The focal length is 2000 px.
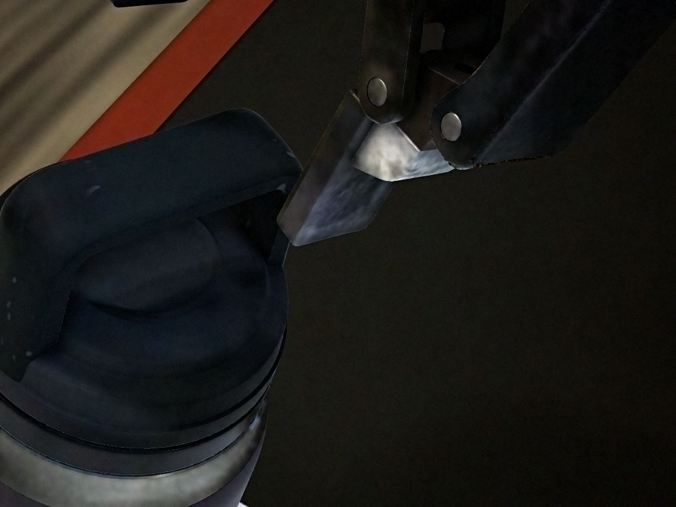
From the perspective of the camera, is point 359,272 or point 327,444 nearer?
point 327,444

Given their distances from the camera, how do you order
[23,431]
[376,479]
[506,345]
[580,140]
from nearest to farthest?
[23,431] < [376,479] < [506,345] < [580,140]

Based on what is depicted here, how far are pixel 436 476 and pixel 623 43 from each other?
52.58 inches

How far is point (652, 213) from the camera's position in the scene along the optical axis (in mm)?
1949

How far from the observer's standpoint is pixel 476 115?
356 millimetres

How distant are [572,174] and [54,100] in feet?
1.663

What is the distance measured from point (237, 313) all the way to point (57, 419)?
0.153 feet

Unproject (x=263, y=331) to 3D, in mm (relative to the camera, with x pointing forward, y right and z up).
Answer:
(455, -17, -18)

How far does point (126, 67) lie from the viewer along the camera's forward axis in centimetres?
187.7

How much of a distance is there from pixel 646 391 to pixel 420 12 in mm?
1462

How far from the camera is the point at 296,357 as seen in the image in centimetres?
170.8

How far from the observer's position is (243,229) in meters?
0.468

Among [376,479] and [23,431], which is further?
[376,479]

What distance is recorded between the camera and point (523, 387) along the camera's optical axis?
1.758 meters

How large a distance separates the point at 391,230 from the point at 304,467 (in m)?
0.290

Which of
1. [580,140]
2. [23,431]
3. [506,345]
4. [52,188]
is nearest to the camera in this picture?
[52,188]

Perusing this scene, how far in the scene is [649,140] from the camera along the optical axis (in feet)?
6.618

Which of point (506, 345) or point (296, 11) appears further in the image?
point (296, 11)

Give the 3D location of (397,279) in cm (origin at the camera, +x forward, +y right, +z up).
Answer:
(179.9, 5.4, -2.3)

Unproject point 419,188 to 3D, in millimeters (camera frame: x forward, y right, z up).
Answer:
(1882, 77, 61)

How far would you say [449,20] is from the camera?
0.388m

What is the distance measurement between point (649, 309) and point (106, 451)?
145.9 centimetres

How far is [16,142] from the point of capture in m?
1.778
